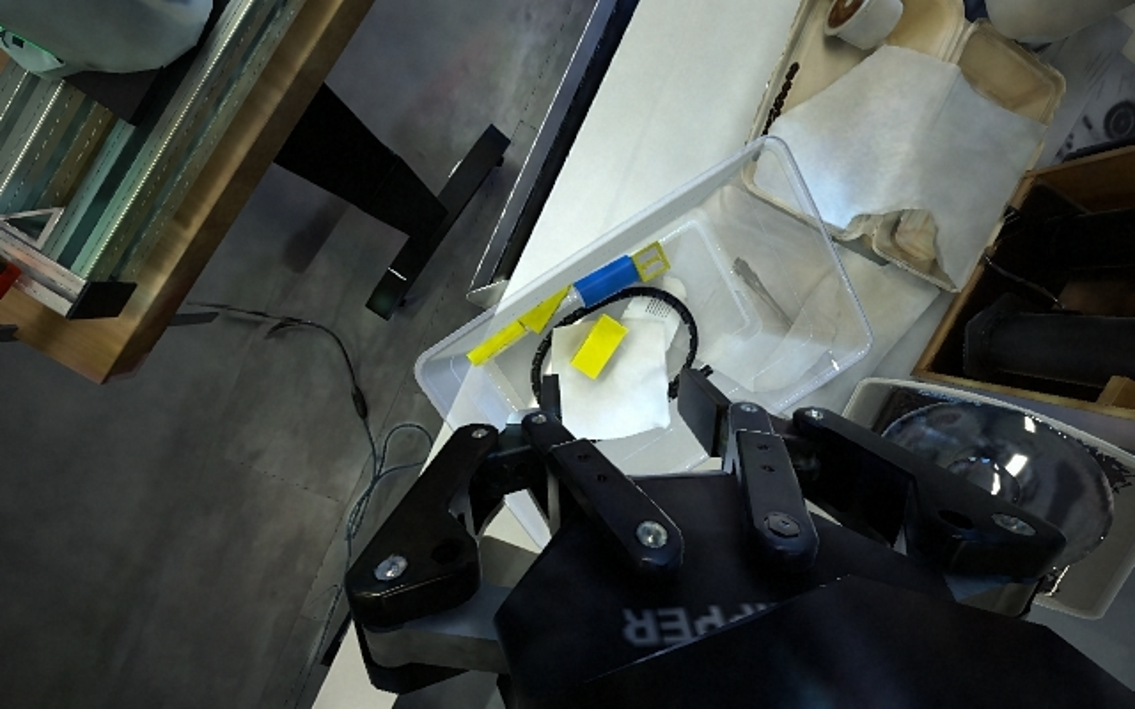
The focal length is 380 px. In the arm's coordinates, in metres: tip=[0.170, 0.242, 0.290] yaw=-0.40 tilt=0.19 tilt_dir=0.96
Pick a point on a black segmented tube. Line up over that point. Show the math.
Black segmented tube: pixel (678, 307)
Spot straight below the gripper: (568, 336)
Error right in the picture: about 0.115 m
Error up in the picture: about 0.026 m
Picture right, in the arm's axes = (cos(yaw), sin(yaw)) = (cos(-0.40), sin(-0.40)) = (0.921, -0.389)
Picture up, in the arm's axes = (-sin(yaw), cos(yaw)) = (0.389, 0.921)
Move = error right * picture right + error up * picture up = 0.115 * (0.921, -0.389) + 0.026 * (0.389, 0.921) = (0.116, -0.021) m
Target = tip + move = (0.170, 0.242) + (0.116, -0.021) = (0.286, 0.221) m
Distance to move = sqrt(0.116^2 + (-0.021)^2) = 0.118 m
Already lined up (within 0.02 m)? 0.118 >= 0.02, so no
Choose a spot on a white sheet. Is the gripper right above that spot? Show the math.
White sheet: pixel (928, 117)
Spot straight below the gripper: (568, 336)
Error right in the picture: about 0.344 m
Error up in the picture: about 0.198 m
Picture right, in the arm's axes = (cos(yaw), sin(yaw)) = (cos(-0.40), sin(-0.40)) = (0.921, -0.389)
Picture up, in the arm's axes = (-sin(yaw), cos(yaw)) = (0.389, 0.921)
Move = error right * picture right + error up * picture up = 0.344 * (0.921, -0.389) + 0.198 * (0.389, 0.921) = (0.394, 0.049) m
Target = tip + move = (0.170, 0.242) + (0.394, 0.049) = (0.564, 0.291) m
Distance to move = sqrt(0.394^2 + 0.049^2) = 0.397 m
Lined up (within 0.02 m)? 0.397 >= 0.02, so no
